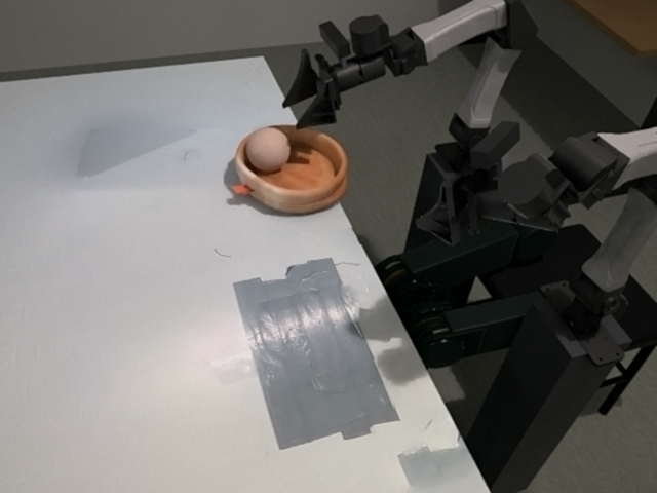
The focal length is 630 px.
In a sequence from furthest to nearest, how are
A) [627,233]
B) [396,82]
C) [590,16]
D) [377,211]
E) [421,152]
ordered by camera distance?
[396,82] → [421,152] → [377,211] → [590,16] → [627,233]

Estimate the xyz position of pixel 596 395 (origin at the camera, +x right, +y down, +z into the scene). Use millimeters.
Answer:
(824, 459, 1932)

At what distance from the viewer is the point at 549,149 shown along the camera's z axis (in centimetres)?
282.7

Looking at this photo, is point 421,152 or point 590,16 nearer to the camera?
point 590,16

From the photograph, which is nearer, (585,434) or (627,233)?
(627,233)

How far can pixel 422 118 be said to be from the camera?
9.573 ft

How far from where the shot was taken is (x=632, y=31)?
2.068 metres

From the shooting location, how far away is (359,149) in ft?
8.904

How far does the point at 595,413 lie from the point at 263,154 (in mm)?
1320

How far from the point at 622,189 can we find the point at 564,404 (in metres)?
1.565

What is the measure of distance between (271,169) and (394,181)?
136.0 centimetres

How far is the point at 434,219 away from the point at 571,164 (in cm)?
20.3

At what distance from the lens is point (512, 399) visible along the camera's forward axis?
55.64 inches

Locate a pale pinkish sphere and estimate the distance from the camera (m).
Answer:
[262, 153], 1.249 m

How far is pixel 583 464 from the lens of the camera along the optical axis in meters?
1.769

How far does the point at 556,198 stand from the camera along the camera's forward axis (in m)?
0.788

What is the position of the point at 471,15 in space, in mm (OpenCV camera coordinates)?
(280, -450, 1230)

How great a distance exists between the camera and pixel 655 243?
244.0 centimetres
